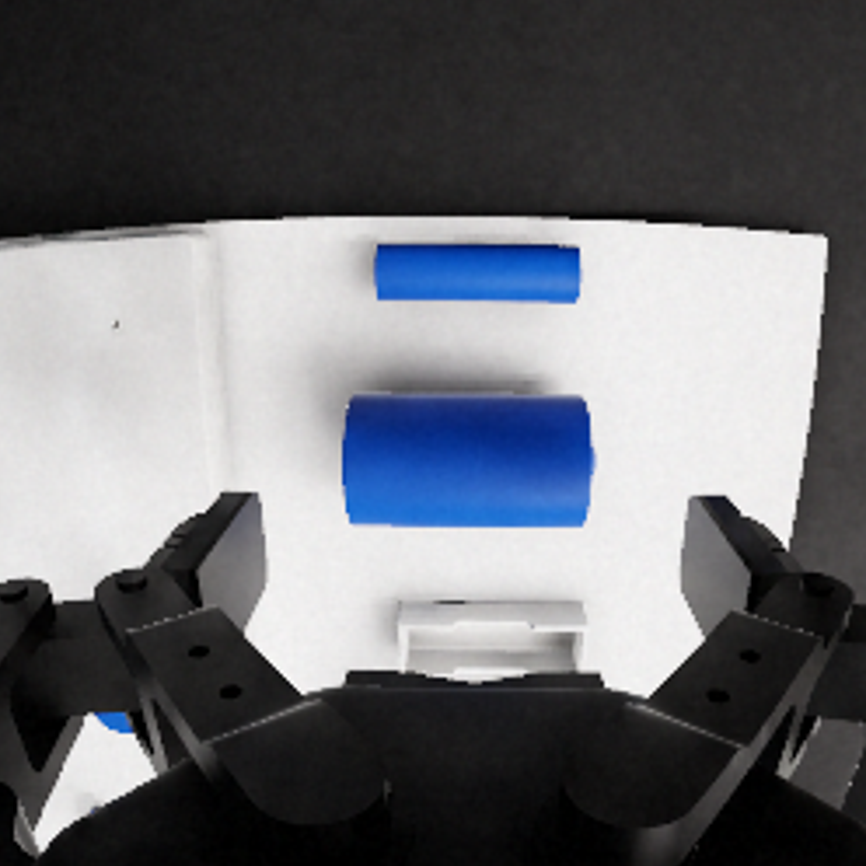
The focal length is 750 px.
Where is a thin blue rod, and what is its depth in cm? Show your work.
Location: (473, 263)
Edge pixels: (374, 269), (582, 275)
Size in the image = √((582 − 374)² + (275 − 269)²) = 208 px
True size ≈ 5.0 cm
Distance = focal length × true size / size in the image = 750 × 5.0 / 208 = 18.0 cm
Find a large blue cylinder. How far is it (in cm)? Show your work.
Location: (536, 487)
Edge pixels: (342, 460), (597, 460)
Size in the image = 597 − 342 = 255 px
True size ≈ 5.8 cm
Distance = focal length × true size / size in the image = 750 × 5.8 / 255 = 17.1 cm
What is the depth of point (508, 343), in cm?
19.4
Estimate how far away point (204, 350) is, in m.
0.186
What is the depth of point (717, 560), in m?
0.123
